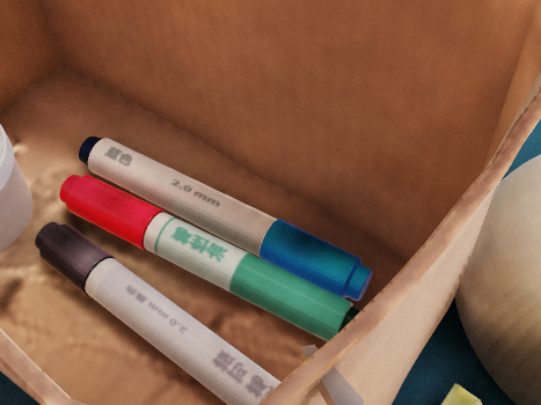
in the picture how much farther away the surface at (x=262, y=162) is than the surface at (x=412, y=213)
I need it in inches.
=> 1.7 inches
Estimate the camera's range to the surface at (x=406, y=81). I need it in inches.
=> 8.1 inches
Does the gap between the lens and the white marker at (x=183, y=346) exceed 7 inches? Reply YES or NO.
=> YES
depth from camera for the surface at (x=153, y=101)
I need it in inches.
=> 12.8 inches
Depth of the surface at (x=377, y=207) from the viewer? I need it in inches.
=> 10.7 inches
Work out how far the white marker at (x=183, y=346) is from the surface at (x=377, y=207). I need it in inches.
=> 3.5 inches
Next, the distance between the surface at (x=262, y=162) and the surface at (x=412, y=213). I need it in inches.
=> 2.9 inches
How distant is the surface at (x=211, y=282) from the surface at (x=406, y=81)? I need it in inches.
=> 4.8 inches
